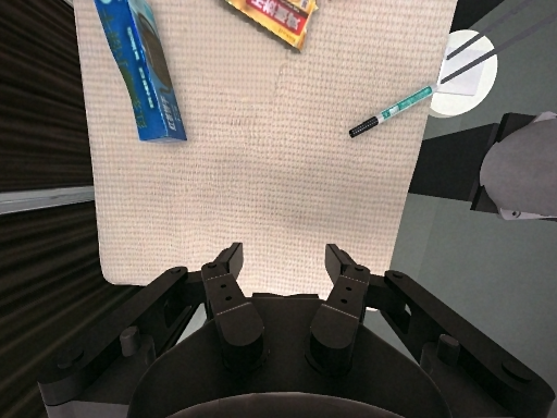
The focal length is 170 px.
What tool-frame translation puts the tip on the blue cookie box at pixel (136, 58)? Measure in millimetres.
Left 208 mm, up 228 mm, forward 137 mm.
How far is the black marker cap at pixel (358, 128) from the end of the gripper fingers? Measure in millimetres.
260 mm.
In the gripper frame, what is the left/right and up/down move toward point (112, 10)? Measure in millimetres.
Left 231 mm, up 283 mm.
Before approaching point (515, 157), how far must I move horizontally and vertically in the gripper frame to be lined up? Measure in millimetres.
Right 368 mm, up 94 mm.
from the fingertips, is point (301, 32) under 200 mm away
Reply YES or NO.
NO.
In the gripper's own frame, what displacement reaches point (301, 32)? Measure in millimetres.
Right 27 mm, up 282 mm, forward 175 mm.
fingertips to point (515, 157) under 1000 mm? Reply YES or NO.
YES.
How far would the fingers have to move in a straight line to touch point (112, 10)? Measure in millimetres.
389 mm.
